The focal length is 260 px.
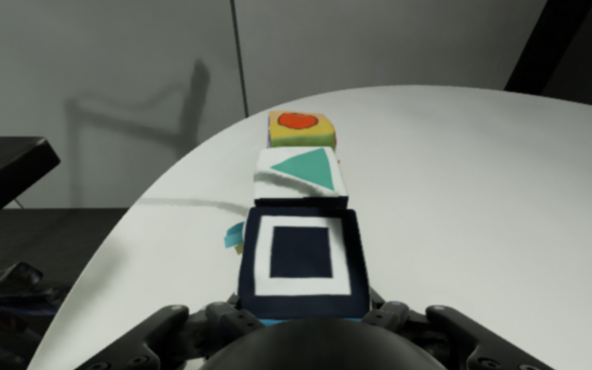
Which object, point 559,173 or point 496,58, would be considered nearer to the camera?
point 559,173

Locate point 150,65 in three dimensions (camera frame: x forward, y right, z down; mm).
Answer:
(920, -516, -424)

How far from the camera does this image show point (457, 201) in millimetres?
319

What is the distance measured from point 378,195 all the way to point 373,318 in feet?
0.79

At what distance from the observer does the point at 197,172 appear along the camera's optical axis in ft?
1.20

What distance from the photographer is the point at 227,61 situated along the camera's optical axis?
91.1cm

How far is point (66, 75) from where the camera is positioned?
37.10 inches

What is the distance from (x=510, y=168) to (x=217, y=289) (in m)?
0.42

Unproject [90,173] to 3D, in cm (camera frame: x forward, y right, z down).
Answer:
(121.8, -95.5, -5.5)

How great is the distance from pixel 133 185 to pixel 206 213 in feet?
3.86

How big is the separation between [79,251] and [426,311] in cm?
147.2

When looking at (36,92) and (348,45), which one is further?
(36,92)

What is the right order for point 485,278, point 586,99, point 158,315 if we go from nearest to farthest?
point 158,315 → point 485,278 → point 586,99

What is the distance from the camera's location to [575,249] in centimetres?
26.4

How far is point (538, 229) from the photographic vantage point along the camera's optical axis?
0.28 meters

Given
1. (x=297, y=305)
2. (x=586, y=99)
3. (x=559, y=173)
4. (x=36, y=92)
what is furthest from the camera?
(x=36, y=92)

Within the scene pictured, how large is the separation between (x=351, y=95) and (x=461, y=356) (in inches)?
22.42

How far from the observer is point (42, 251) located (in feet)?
3.82

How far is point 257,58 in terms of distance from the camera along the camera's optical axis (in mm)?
905

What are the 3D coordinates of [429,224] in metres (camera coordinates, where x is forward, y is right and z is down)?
(0.290, 0.149, 0.044)

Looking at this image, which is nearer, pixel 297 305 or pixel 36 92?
pixel 297 305

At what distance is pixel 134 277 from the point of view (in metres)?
0.24

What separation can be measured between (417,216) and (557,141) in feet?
1.14
